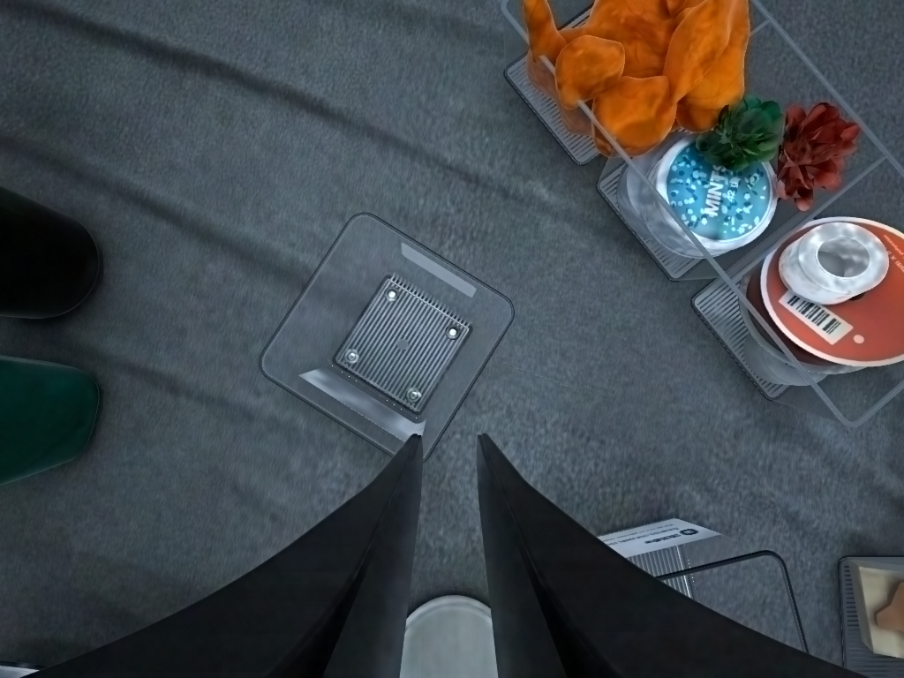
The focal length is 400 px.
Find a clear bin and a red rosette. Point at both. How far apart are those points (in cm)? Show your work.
Clear bin: at (412, 346), depth ≈ 28.4 cm
Red rosette: at (797, 154), depth ≈ 24.7 cm
Offset across the image ≈ 27.0 cm
Depth offset = 28.4 − 24.7 = 3.7 cm
Straight-line distance = √(offset across the image² + depth offset²) = √(27.0² + 3.7²) = 27.3 cm
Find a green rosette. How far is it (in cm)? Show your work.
Location: (760, 141)
Opposite edges: (720, 112), (772, 158)
Apparent size = √((772 − 720)² + (158 − 112)²) = 69 px
Real size ≈ 4.3 cm
Depth = focal length × real size / apparent size = 400 × 4.3 / 69 = 24.9 cm
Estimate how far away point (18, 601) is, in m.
0.271
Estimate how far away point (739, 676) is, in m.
0.027
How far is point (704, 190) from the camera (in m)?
0.255
